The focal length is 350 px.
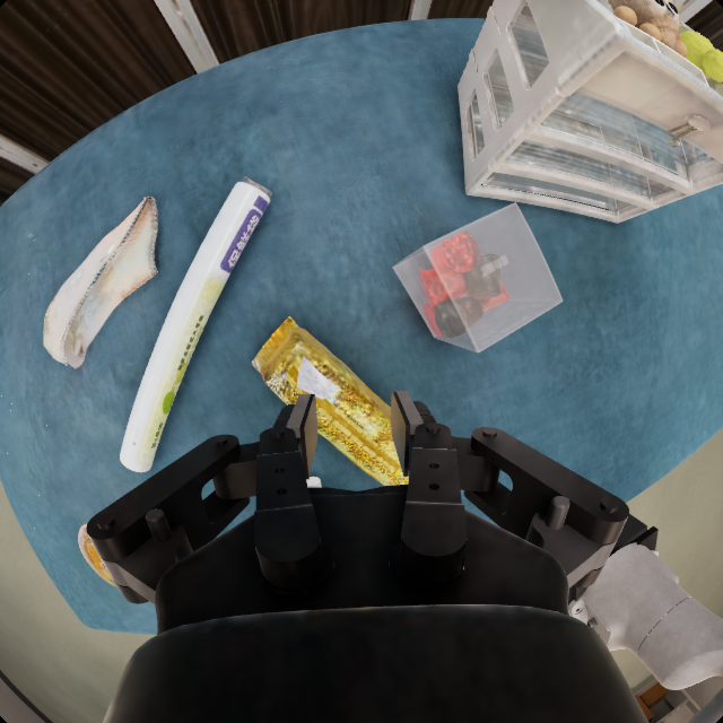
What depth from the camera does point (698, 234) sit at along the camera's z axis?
337mm

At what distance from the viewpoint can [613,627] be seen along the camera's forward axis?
28.8 centimetres

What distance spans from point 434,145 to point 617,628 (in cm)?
65.5

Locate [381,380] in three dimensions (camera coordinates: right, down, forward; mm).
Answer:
(19, 18, 336)

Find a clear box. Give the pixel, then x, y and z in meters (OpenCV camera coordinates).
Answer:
(468,294), at (0.070, -0.044, 0.219)

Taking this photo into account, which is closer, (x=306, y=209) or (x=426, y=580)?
(x=426, y=580)

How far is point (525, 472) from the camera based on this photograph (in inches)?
3.36

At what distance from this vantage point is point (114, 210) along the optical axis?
30.7 centimetres

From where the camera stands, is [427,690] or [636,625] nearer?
[427,690]

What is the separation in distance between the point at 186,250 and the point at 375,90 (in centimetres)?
27.0

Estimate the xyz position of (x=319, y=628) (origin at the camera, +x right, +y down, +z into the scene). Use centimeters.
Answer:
(-0.4, 2.2, 2.3)

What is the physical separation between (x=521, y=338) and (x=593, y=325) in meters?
0.103

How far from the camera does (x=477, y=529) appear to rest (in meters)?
0.067

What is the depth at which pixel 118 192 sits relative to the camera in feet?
0.999

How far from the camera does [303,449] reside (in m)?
0.121

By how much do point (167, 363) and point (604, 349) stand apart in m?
0.471

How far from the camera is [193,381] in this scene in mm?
329

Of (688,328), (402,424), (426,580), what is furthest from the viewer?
(688,328)
